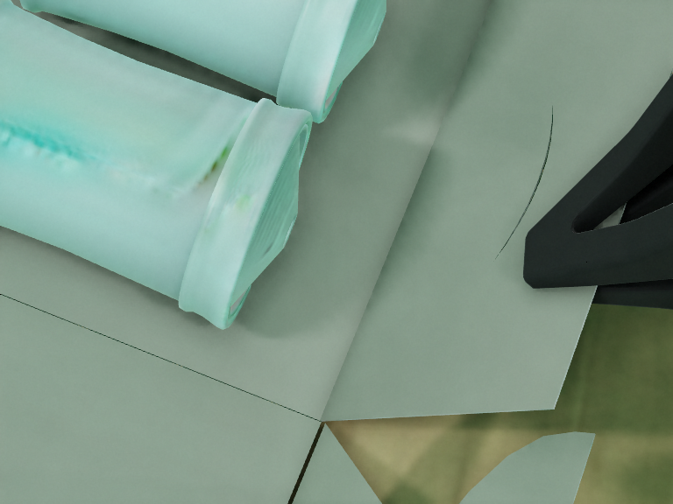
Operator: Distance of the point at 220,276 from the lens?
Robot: About 17.5 inches
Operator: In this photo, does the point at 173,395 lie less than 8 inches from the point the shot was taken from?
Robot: Nope
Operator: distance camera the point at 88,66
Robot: About 17.8 inches
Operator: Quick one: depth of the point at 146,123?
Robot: About 17.5 inches
